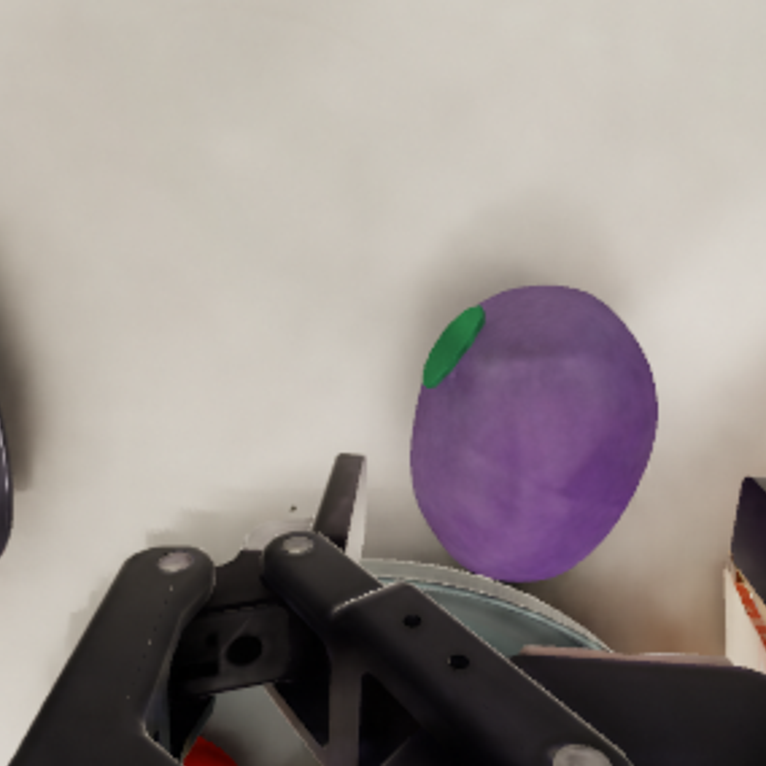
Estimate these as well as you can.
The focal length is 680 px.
Looking at the purple rounded toy at [551, 405], how wide is it (centimetres)? -> approx. 6.4 cm
The purple rounded toy at [551, 405] — depth (centimetres)? -> approx. 16.6 cm
